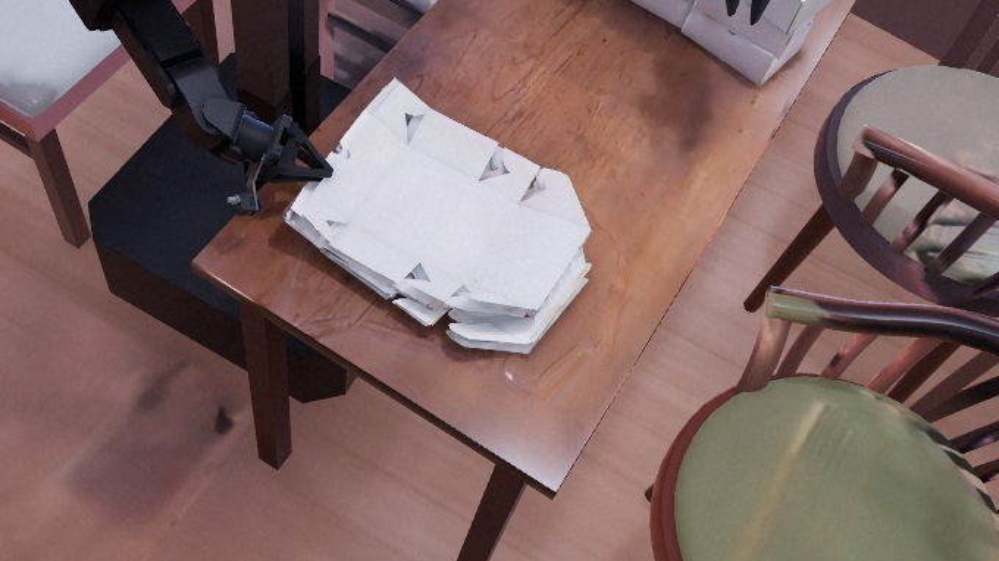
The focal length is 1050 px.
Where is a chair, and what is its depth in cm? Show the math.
Position in the image: (782, 551)
Opposite edges: (645, 494), (989, 494)
Apparent span = 989 - 645 = 344 px
Actual span: about 53.7 cm
Distance from the camera = focal length * actual span / apparent span = 1050 * 53.7 / 344 = 163.9 cm
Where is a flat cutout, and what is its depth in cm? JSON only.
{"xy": [387, 94], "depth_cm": 153.1}
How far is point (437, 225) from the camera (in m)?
1.47
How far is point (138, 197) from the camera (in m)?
2.09
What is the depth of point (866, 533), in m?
1.58
